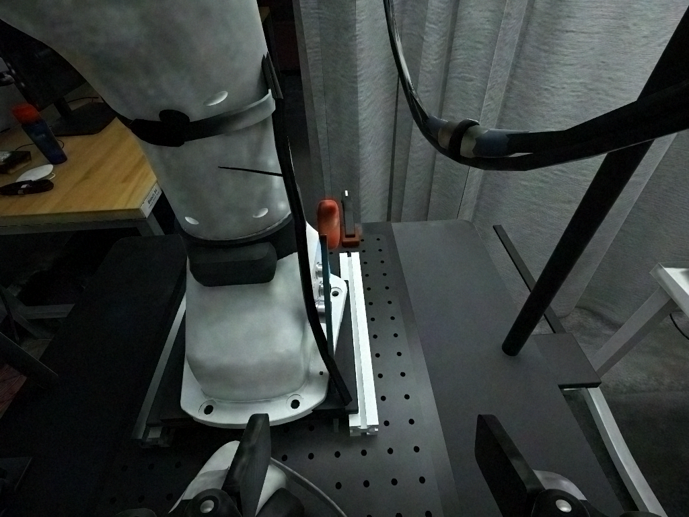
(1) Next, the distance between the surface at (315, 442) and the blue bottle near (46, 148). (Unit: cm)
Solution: 162.4 cm
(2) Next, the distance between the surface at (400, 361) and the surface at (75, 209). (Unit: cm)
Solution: 127.3 cm
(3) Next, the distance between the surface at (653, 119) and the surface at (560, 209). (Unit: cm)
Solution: 115.9 cm
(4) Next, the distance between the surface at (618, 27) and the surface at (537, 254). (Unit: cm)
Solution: 65.8 cm
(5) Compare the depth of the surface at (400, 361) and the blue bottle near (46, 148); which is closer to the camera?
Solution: the surface at (400, 361)
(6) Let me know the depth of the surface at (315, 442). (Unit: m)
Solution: 0.333 m
